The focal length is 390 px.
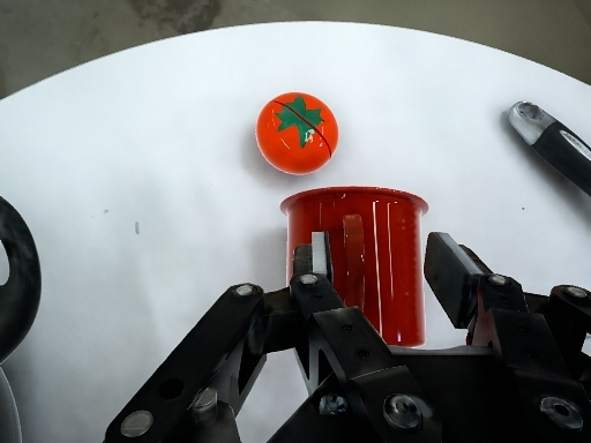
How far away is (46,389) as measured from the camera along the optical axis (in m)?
0.243

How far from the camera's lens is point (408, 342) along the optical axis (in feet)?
0.647

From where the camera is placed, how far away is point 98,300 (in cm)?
26.1

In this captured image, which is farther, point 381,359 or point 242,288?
point 242,288

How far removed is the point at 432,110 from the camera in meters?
0.329

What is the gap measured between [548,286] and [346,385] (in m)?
0.280

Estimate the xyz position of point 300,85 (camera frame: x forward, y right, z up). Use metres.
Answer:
(0.323, 0.004, 0.111)

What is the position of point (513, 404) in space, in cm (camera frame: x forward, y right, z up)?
(7.3, 4.0, -3.4)

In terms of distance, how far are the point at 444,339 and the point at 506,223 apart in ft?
0.344

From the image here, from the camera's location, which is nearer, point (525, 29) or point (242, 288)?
point (242, 288)

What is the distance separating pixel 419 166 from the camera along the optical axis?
312 millimetres

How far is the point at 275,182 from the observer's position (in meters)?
0.297

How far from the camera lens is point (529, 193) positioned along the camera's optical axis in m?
0.314

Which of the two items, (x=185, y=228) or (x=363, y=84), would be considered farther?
(x=363, y=84)

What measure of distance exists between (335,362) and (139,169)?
25.0 cm

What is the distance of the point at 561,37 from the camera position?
132.6cm

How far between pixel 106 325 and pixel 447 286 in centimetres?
21.6
